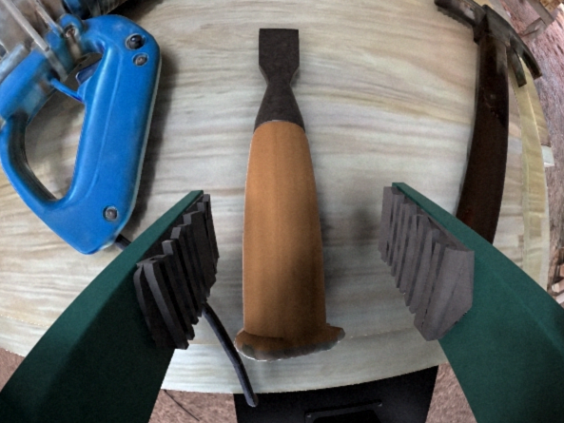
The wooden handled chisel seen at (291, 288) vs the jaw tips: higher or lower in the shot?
Lower

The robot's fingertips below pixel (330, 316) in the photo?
No

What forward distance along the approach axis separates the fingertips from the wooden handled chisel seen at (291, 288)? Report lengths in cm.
Around 0.8 cm

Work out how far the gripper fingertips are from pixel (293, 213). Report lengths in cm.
Around 2.7 cm

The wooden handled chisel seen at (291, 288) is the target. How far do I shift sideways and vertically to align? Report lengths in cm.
Left: 0.2 cm and down: 3.3 cm

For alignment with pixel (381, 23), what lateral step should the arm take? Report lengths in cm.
Right: 6.9 cm

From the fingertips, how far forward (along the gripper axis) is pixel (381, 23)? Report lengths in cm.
Around 13.2 cm

